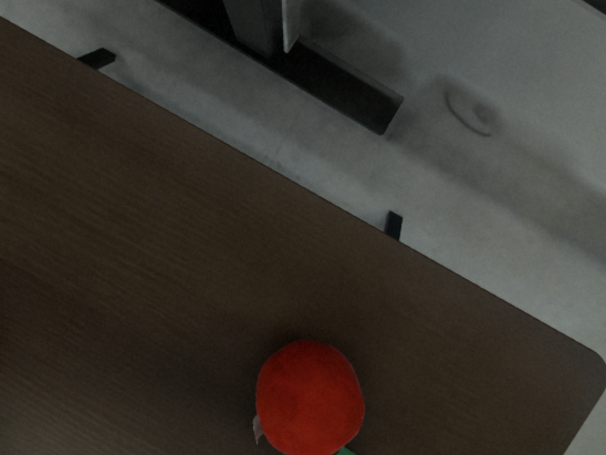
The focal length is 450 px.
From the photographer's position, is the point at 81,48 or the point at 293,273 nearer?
the point at 293,273

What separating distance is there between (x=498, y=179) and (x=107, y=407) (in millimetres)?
885

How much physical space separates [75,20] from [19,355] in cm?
87.7

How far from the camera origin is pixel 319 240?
0.230 metres

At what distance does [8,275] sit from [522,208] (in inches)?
36.92

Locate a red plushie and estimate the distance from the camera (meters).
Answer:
[307,374], 0.193 meters

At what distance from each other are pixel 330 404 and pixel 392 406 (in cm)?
6.5

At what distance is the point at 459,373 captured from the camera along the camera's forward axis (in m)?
0.238

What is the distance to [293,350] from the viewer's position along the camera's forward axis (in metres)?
0.205

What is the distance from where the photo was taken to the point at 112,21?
2.946 feet

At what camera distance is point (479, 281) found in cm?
95.2

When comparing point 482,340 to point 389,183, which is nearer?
point 482,340

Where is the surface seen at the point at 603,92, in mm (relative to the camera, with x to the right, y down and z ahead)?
(606, -272, 927)

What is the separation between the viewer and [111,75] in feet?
2.972

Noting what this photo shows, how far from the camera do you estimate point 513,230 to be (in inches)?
37.21

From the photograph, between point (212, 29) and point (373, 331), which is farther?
point (212, 29)

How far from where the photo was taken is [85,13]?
896 millimetres

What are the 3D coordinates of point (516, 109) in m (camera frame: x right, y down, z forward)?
(0.433, -0.239, 0.926)
